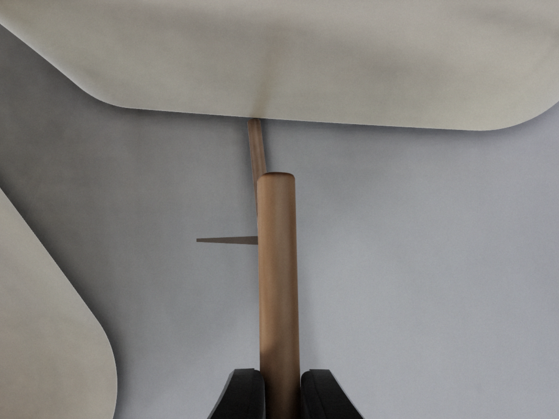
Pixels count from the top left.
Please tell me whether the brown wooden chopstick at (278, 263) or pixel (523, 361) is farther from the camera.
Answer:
pixel (523, 361)
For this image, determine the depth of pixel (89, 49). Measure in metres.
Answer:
0.211
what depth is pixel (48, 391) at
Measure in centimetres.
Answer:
18.8
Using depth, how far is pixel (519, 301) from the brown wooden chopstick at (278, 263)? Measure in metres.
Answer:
0.161
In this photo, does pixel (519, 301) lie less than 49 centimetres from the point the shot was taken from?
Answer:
yep
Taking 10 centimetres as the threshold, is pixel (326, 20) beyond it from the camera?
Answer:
yep
